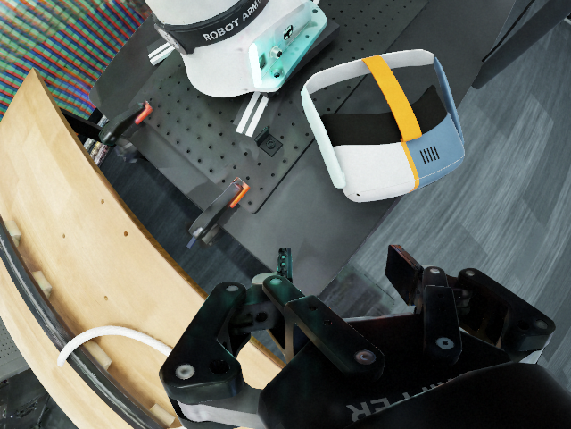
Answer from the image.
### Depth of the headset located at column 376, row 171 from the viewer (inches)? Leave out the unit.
11.3

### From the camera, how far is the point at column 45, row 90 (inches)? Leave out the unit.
17.6

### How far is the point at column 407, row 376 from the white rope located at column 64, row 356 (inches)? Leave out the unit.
21.9

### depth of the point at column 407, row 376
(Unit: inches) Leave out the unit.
2.4

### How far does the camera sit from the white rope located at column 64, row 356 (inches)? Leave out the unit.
13.2

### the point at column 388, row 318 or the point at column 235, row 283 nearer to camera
point at column 388, row 318

